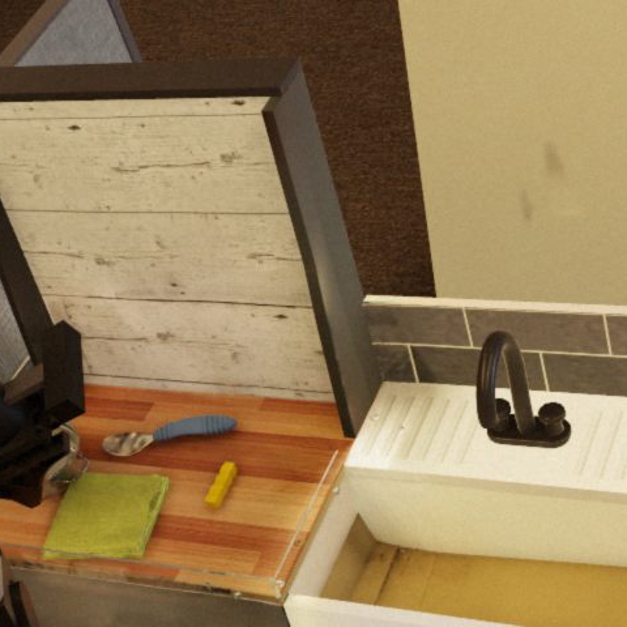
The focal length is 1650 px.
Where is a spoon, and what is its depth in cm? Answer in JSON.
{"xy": [193, 425], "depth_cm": 159.2}
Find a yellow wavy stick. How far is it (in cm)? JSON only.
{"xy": [222, 477], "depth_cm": 152.9}
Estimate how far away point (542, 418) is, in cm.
144.1
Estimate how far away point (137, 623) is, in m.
1.555
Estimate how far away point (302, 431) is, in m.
1.565
